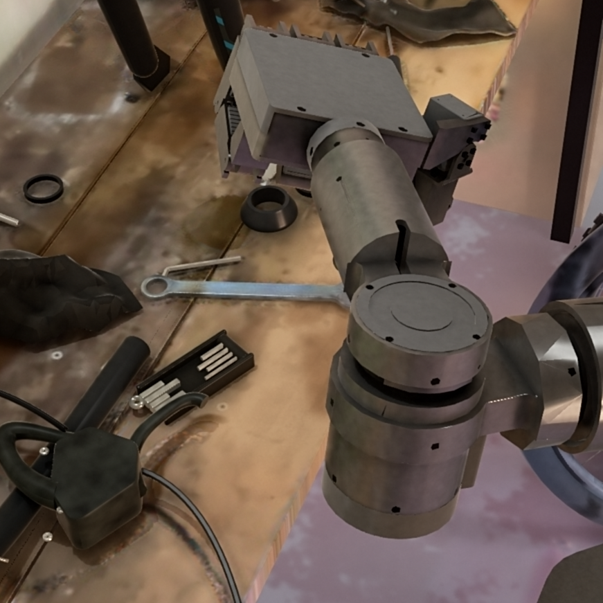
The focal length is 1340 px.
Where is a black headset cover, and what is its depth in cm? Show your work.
Position in the image: (257, 221)
Edge pixels: (250, 192), (286, 228)
Apparent size = √((286 - 250)² + (228 - 192)²) = 51 px
Physical size ≈ 4.4 cm
Distance = focal length · physical size / apparent size = 1340 · 4.4 / 51 = 115.6 cm
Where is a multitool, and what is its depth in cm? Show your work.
Position in the image: (215, 374)
Edge pixels: (147, 407), (241, 347)
Apparent size = √((241 - 147)² + (407 - 347)²) = 112 px
Physical size ≈ 8.5 cm
Distance = focal length · physical size / apparent size = 1340 · 8.5 / 112 = 101.7 cm
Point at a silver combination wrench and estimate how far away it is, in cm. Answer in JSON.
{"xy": [187, 286], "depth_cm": 106.0}
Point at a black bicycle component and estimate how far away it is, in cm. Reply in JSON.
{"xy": [70, 481], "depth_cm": 87.6}
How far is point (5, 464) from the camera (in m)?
0.890
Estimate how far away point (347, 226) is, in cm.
63.5
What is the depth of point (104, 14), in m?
1.158
